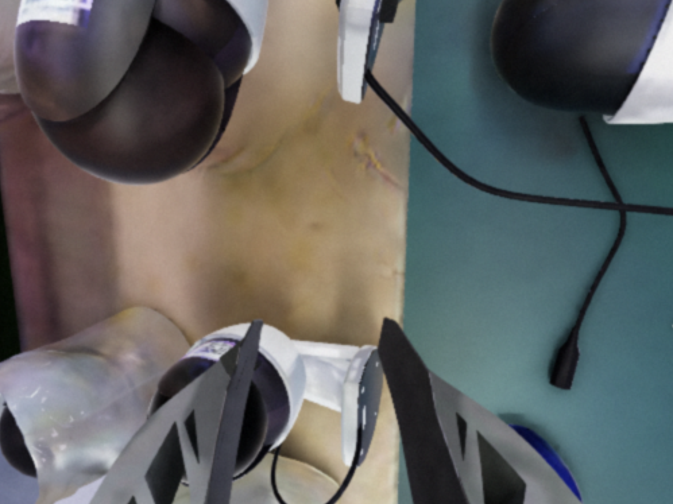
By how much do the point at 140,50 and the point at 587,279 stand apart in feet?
1.16

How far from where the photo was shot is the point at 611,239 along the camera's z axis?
35.2 centimetres

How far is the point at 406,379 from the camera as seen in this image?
3.53 inches

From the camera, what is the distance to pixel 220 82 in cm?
19.4

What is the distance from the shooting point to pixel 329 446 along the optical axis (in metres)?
0.41

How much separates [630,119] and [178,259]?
0.38m

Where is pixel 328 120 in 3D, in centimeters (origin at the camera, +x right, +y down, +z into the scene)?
(-1.1, -11.3, 36.9)

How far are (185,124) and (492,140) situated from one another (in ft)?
0.86

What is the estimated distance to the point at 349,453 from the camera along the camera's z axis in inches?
11.86

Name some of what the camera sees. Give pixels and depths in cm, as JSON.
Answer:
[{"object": "black cable", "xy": [561, 367], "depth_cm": 35.7}]

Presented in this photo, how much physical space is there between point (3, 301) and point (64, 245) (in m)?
0.14

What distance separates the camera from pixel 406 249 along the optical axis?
37.9 centimetres

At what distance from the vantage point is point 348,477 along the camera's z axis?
10.65 inches

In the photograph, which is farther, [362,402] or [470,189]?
[470,189]

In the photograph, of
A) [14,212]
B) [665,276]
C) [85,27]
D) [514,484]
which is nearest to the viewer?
[514,484]

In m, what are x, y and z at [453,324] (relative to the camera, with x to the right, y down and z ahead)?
(0.100, 0.065, 0.381)

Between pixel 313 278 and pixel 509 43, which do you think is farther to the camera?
pixel 313 278

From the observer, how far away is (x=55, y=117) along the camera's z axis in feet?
0.51
